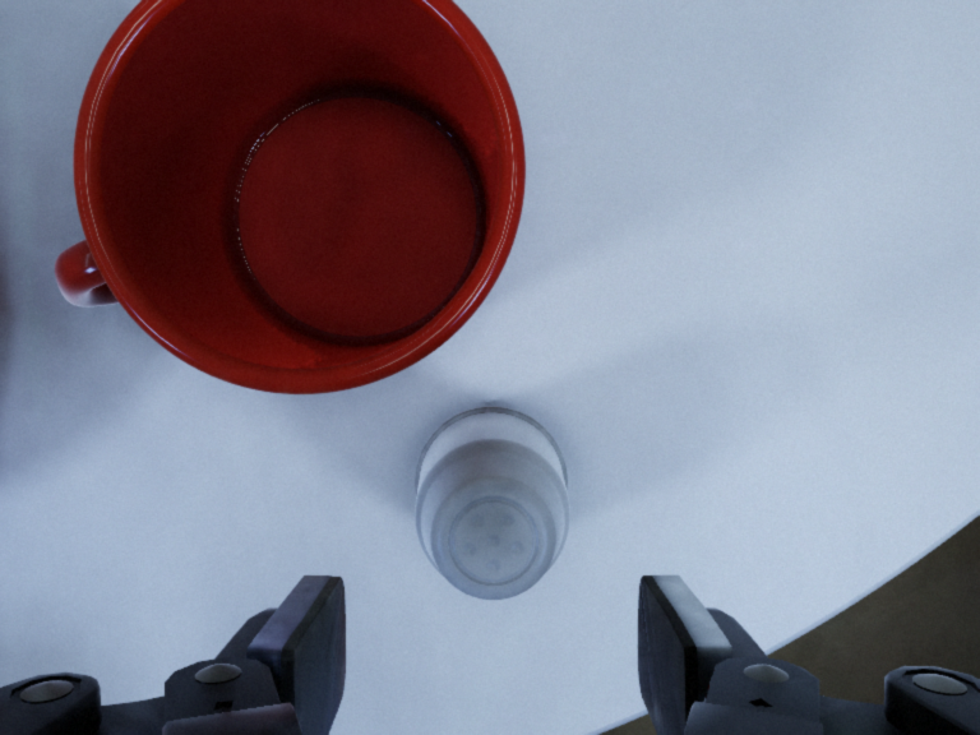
(1) how far to the grey shaker from the fingertips
In cm, please.
Solution: 5.2 centimetres
(2) What tool-frame translation puts the tip on the red cup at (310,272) (cm)?
Solution: 5.4 centimetres to the left; 6.9 centimetres up; 10.1 centimetres forward
(3) Pixel (451,31) — how much sideways and how much up or down to line up (cm)?
Solution: 0.8 centimetres to the left; 11.2 centimetres up
(4) Are the jaws nearer pixel (502,534) or pixel (465,124)?
Solution: pixel (502,534)
(5) Tell me how far into the scene pixel (451,31) sits, measured from the camera. In cm, please.
Solution: 16.8 centimetres
